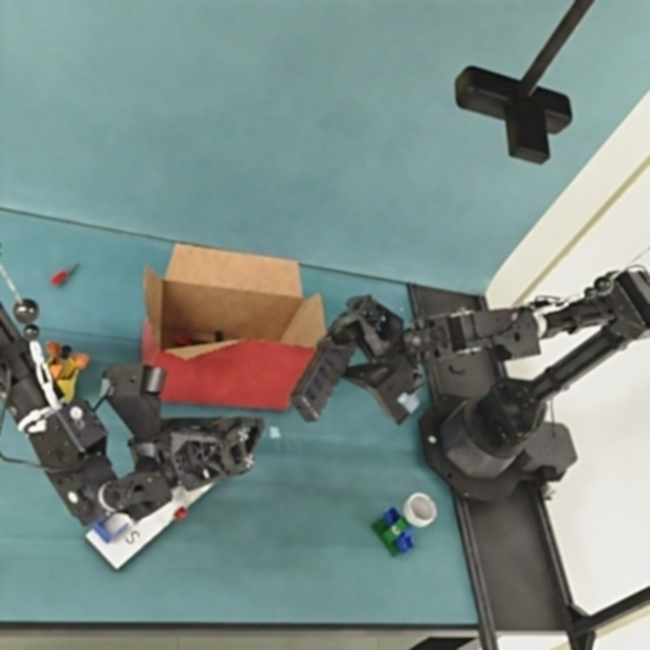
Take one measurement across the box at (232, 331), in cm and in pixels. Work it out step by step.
Actual size ~ 24.7 cm
Edge pixels: (227, 405), (239, 253)
Size in the image = sqrt((239 - 227)**2 + (405 - 253)**2) = 152 px
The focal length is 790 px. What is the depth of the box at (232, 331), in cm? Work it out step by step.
Distance from the camera = focal length * actual size / size in the image = 790 * 24.7 / 152 = 128.4 cm
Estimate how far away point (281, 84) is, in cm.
123.6
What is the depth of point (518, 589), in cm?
131.0
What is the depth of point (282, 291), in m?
1.304
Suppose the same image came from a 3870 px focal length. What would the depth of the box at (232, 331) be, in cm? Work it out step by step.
Distance from the camera = focal length * actual size / size in the image = 3870 * 24.7 / 152 = 628.9 cm
